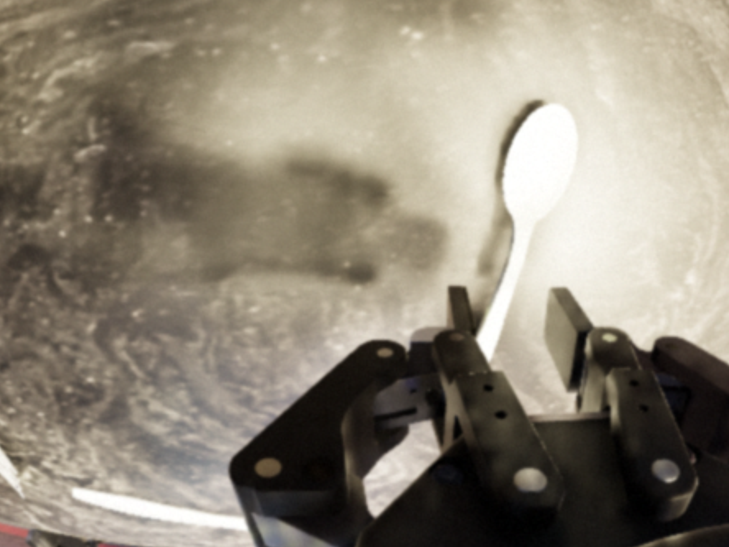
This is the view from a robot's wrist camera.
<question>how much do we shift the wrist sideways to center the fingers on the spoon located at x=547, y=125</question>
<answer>right: 22 mm</answer>
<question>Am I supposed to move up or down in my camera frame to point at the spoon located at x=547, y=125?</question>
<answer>up</answer>
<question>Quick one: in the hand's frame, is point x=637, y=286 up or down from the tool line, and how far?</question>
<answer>down: 19 mm</answer>
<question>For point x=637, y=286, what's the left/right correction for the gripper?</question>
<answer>right: 90 mm</answer>
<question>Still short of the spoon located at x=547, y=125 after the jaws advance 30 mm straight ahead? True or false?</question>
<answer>true</answer>
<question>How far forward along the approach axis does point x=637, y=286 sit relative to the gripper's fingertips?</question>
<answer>69 mm</answer>
